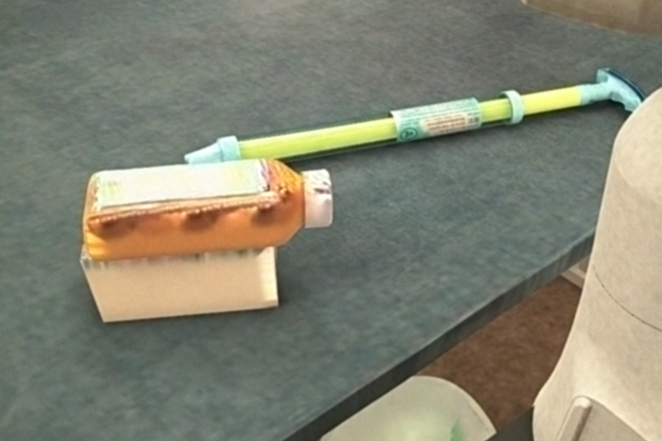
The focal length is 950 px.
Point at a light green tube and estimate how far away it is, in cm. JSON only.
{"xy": [628, 91], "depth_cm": 88.4}
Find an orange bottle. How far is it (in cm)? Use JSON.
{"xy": [221, 219], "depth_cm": 60.8}
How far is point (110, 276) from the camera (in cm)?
63.1
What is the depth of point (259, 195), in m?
0.616
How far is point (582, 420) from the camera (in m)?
0.499
